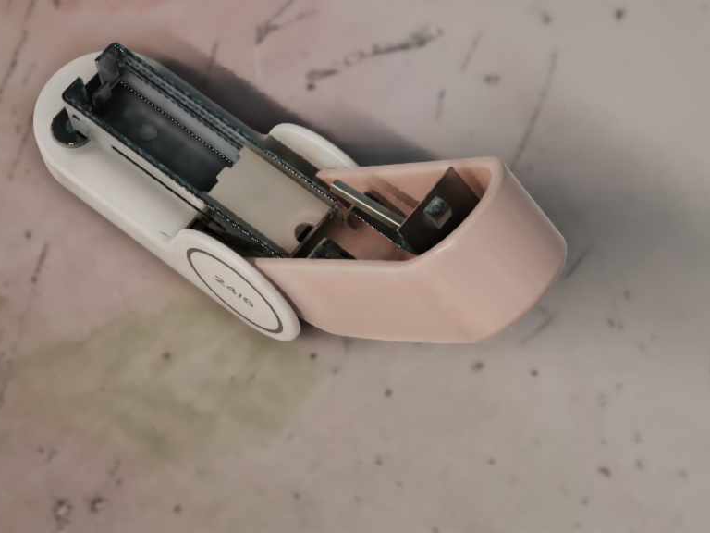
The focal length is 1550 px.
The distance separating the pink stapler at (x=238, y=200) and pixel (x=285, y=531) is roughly 5.5 centimetres.
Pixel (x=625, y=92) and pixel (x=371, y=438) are 8.2 centimetres apart.
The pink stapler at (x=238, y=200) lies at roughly 25.6 centimetres from the camera.
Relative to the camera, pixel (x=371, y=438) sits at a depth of 26.3 centimetres.
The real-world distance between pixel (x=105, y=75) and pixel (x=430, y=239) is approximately 8.4 centimetres.
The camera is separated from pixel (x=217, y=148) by 26.7 centimetres.
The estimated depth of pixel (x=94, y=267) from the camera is 27.3 centimetres.
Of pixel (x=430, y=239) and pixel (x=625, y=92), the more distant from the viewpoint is pixel (x=625, y=92).
